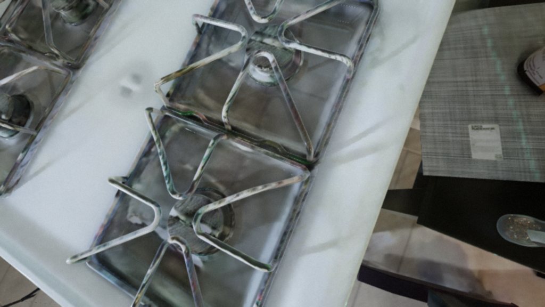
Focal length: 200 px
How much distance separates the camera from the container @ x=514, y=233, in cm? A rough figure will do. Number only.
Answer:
29
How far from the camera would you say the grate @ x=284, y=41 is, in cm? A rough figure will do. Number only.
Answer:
22
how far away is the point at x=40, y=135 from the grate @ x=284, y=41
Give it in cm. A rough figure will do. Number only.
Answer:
39
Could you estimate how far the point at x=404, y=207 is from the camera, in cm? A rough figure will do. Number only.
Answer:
43
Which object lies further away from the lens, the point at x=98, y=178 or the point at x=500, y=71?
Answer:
point at x=500, y=71
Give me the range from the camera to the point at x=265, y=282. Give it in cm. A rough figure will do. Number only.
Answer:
21
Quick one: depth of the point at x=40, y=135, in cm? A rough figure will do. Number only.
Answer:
30
